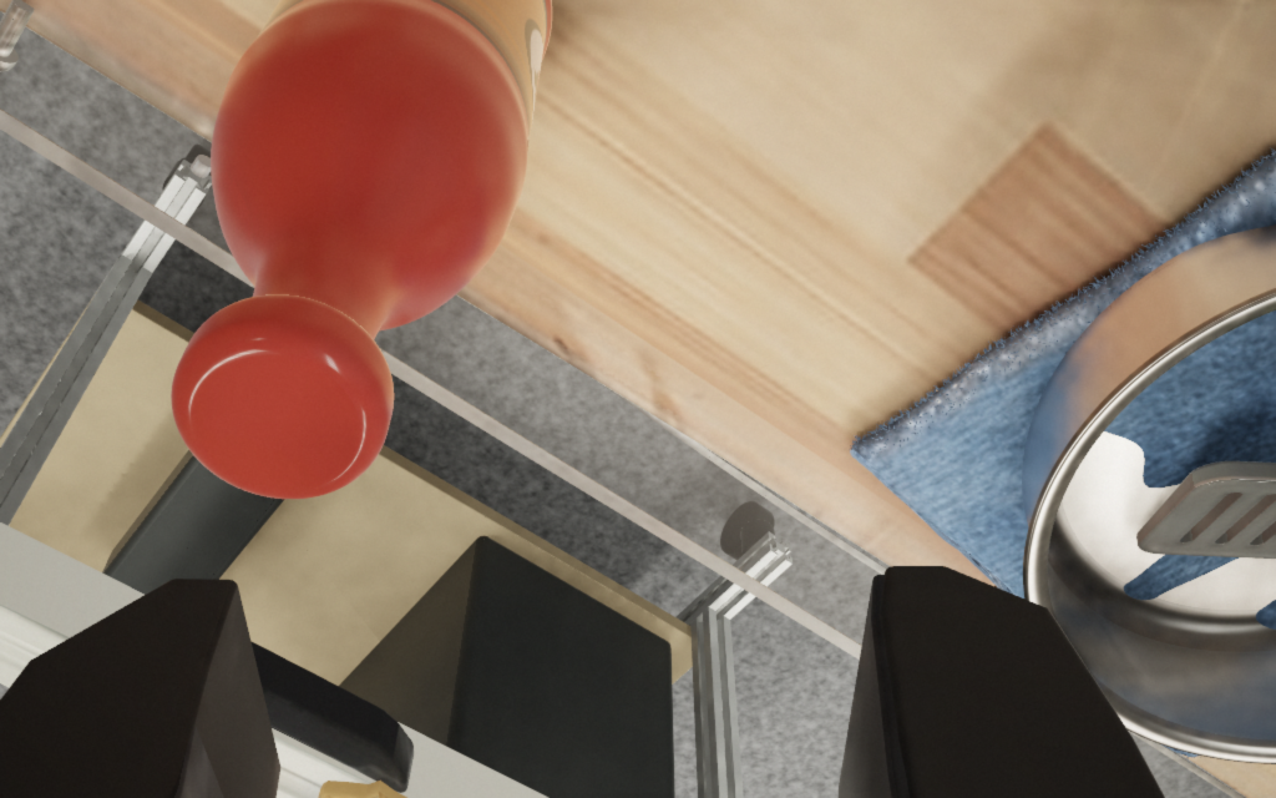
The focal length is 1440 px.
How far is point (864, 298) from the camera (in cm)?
23.7
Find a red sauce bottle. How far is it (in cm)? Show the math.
Pixel: (375, 197)
Opposite edges: (218, 214), (487, 262)
Size in pixels = sqrt((487 - 218)^2 + (262 - 214)^2) = 273 px
Actual size ≈ 2.7 cm
Depth = focal length * actual size / size in pixels = 1440 * 2.7 / 273 = 14.2 cm
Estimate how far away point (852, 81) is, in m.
0.216
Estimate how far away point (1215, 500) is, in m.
0.233
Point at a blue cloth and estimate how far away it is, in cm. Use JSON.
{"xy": [983, 420], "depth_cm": 24.3}
